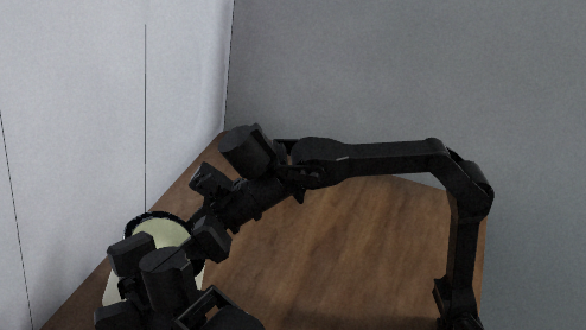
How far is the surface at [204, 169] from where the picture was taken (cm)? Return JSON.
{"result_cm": 88.9}
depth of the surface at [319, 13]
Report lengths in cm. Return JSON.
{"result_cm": 142.2}
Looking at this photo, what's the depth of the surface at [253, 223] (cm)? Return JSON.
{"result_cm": 133.1}
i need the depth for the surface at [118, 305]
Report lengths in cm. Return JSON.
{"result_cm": 77.6}
